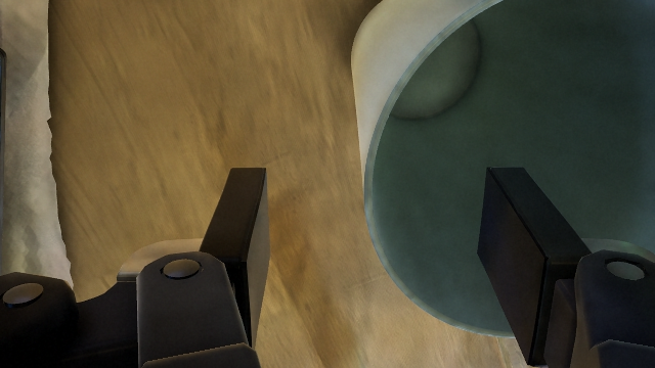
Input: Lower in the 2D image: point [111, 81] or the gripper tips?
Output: the gripper tips
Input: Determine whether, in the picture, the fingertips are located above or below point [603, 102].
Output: below
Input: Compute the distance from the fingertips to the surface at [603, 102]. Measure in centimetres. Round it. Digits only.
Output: 10
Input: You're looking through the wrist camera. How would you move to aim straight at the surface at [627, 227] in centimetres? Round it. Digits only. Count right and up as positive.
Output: [+7, -2]
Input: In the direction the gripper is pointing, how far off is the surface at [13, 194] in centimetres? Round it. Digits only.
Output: 11
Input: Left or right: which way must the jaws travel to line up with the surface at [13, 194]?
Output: left
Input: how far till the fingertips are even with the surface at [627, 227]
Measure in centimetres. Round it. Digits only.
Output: 3
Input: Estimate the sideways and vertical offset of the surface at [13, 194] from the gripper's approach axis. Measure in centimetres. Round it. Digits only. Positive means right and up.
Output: [-14, -5]
